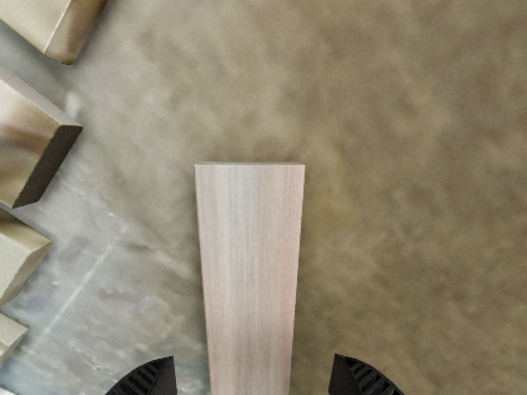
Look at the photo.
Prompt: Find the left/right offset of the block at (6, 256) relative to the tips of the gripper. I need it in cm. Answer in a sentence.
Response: Lining my fingers up with the block at (6, 256) takes a sideways move of 11.7 cm left.

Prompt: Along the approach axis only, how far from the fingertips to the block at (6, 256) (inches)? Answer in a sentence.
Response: The remaining forward travel before the fingers are even with the block at (6, 256) is 0.4 in.

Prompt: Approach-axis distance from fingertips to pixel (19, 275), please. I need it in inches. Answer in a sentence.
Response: The gripper's remaining advance to be level with pixel (19, 275) is 0.5 in.

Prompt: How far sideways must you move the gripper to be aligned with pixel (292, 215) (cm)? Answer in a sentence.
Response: Measured sideways from the fingers, the position of pixel (292, 215) is 1.8 cm right.

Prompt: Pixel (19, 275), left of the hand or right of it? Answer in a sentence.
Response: To reach pixel (19, 275), the hand has to go left.

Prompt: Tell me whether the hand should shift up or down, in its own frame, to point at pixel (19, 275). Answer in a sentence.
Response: For pointing at pixel (19, 275), the required vertical shift in the gripper's frame is up.

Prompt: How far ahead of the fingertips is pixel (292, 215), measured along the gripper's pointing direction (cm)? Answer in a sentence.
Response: Projected onto the approach axis, the distance from the fingertips to pixel (292, 215) comes to 1.1 cm.

